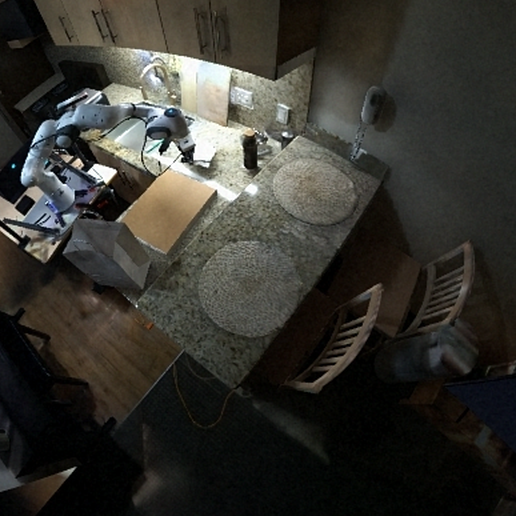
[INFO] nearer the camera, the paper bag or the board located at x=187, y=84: paper bag
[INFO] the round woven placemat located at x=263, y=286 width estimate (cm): 38
